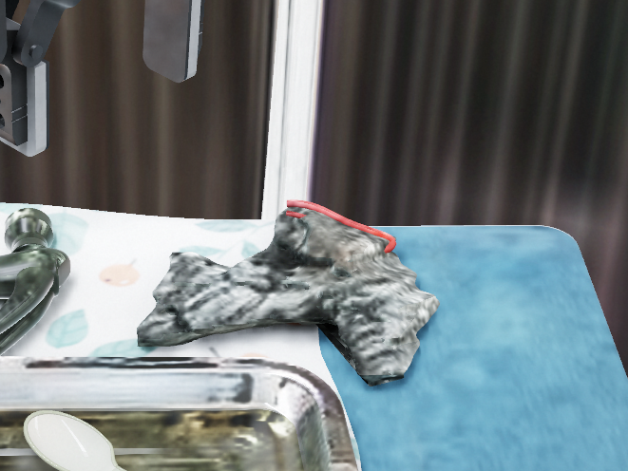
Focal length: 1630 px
Between the spoon located at (70,454) and the spot at (294,141), the one that lies farther from the camera is the spot at (294,141).
The picture puts the spot at (311,43) at a depth of 114.7 cm.
The distance between the lens and the spot at (615,277) is 118.7 cm.
Relative to the spot at (331,215), the spot at (57,128) is further back by 22.0 cm.
The spot at (190,174) lies at roughly 118.9 cm from the camera.
The depth of the dark grey glove located at (377,302) is 83.5 cm.
From the spot at (311,43) to the dark grey glove located at (377,302) it is 35.7 cm.
The spot at (20,169) lies at roughly 111.3 cm from the camera.
